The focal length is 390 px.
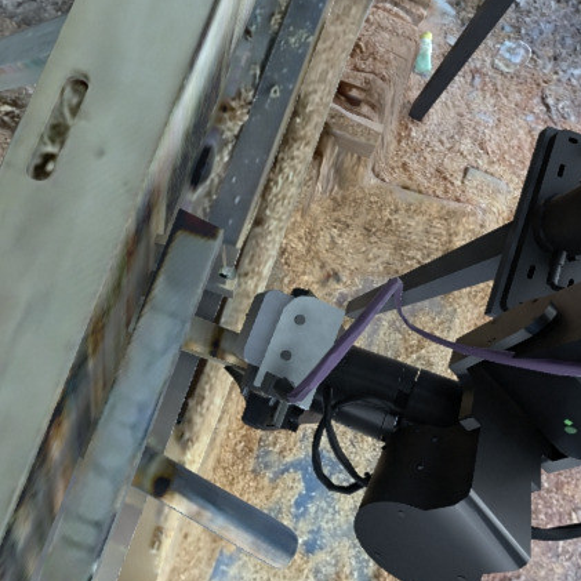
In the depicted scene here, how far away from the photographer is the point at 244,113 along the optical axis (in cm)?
42.5

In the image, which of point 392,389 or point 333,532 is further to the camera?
point 333,532

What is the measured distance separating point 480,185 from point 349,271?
0.483 meters

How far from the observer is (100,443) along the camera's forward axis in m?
0.187

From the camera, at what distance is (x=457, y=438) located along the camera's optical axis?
0.204 metres

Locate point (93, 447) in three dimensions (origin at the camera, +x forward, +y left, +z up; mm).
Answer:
(186, 103, -82)

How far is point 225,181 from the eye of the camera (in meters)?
0.406

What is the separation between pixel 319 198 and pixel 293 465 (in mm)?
748

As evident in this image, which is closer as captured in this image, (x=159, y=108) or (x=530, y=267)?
(x=159, y=108)

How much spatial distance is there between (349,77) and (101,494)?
106.1 cm

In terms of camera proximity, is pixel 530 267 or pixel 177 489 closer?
pixel 177 489

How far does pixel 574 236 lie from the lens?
0.393 meters

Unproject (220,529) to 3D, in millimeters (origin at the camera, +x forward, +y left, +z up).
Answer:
(302, 59, -198)

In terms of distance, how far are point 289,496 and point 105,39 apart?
3.496 ft

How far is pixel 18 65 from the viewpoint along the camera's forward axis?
1.983ft

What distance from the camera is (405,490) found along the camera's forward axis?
0.599ft

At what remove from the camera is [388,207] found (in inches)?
47.42

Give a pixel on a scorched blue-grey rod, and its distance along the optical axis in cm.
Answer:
(191, 491), 30.5 cm
